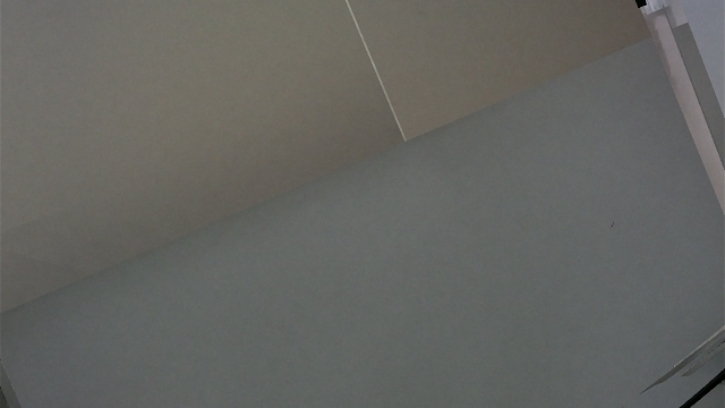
The actual distance between pixel x=482, y=283 and pixel x=692, y=136 is close to 22.8 in.
From the viewpoint of this photo, pixel x=482, y=283 is 50.6 in away.
The camera is separated from pixel x=348, y=170 by 47.1 in.
The range from the camera to pixel x=442, y=126 is 51.1 in.
The camera sees pixel x=337, y=346 at a depth of 45.0 in.
Pixel x=339, y=192 lies at a distance from pixel x=184, y=283 of about 10.0 in.
